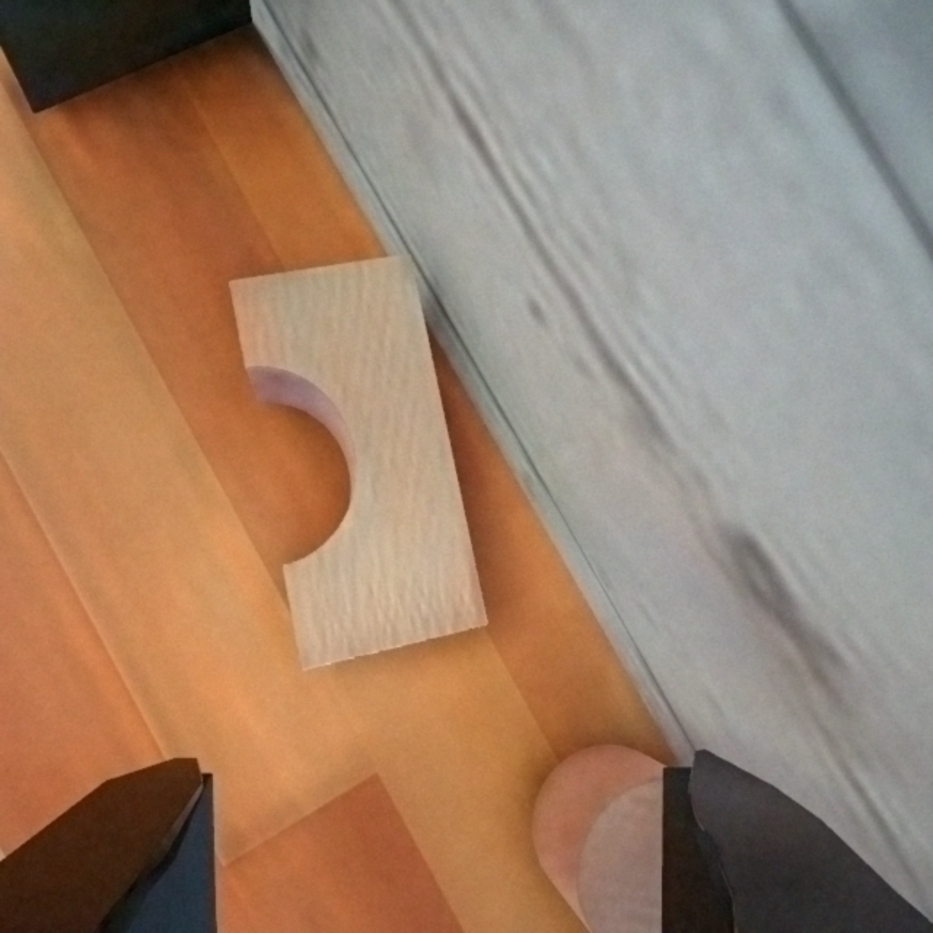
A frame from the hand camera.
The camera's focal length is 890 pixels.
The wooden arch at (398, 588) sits 0.136 m from the camera.
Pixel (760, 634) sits 0.105 m from the camera.
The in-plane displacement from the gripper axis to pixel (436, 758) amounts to 0.002 m to the left and 0.024 m down.
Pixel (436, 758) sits 0.162 m from the camera.
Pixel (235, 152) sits 0.171 m from the camera.
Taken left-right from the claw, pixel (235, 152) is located 0.042 m to the left.
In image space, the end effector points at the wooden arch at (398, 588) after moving up.
